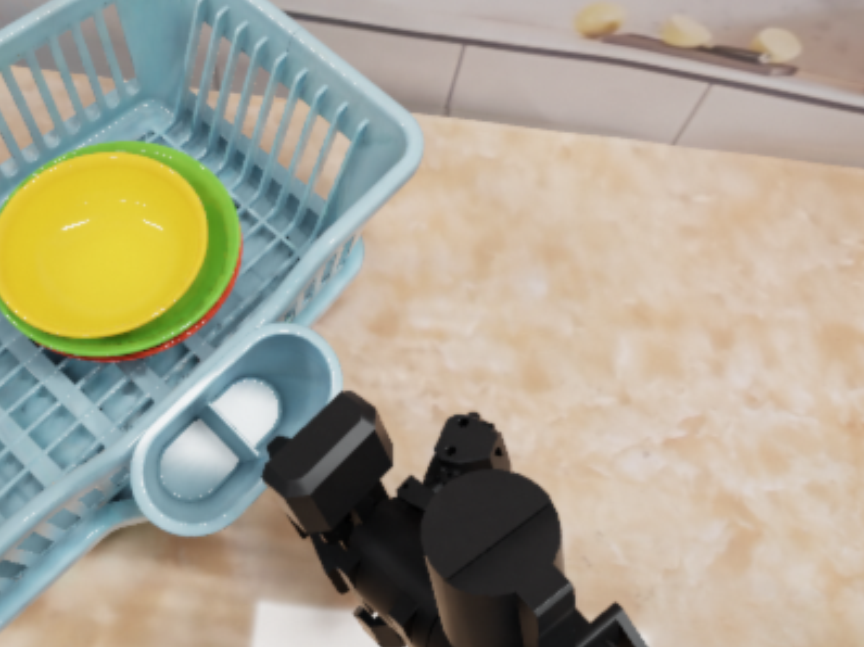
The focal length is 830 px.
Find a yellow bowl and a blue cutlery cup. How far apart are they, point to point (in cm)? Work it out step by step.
Yellow bowl: at (122, 218), depth: about 63.2 cm
Blue cutlery cup: at (233, 400), depth: about 60.5 cm
Difference in the image plane: about 16.0 cm
Depth difference = 63.2 - 60.5 = 2.7 cm
Distance = sqrt(difference in the image plane^2 + depth difference^2) = sqrt(16.0^2 + 2.7^2) = 16.2 cm
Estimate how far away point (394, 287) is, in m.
0.735
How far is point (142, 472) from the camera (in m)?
0.483
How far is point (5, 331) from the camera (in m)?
0.614
